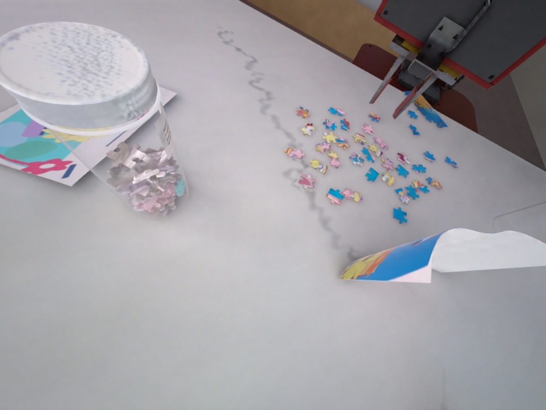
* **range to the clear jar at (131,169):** 11.9 cm
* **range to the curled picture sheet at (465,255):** 18.1 cm
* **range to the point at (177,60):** 28.4 cm
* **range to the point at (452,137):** 36.1 cm
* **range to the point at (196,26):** 32.8 cm
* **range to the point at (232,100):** 27.4 cm
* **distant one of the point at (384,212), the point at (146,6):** The point at (146,6)
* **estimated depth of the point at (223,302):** 16.9 cm
